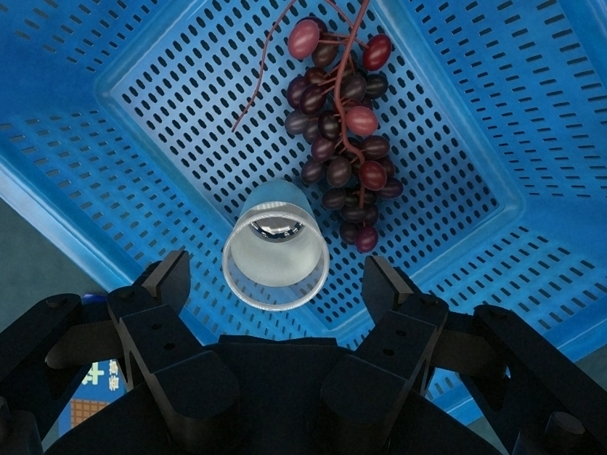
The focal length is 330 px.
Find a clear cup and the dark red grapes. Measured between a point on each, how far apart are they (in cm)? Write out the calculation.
Clear cup: pixel (270, 270), depth ~ 21.1 cm
Dark red grapes: pixel (303, 36), depth ~ 18.2 cm
Offset in the image plane ~ 13.4 cm
Depth offset = 21.1 - 18.2 = 2.9 cm
Straight-line distance = sqrt(offset in the image plane**2 + depth offset**2) = sqrt(13.4**2 + 2.9**2) = 13.7 cm
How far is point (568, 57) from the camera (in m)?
0.15
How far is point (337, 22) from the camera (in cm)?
22.0
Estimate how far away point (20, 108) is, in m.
0.17
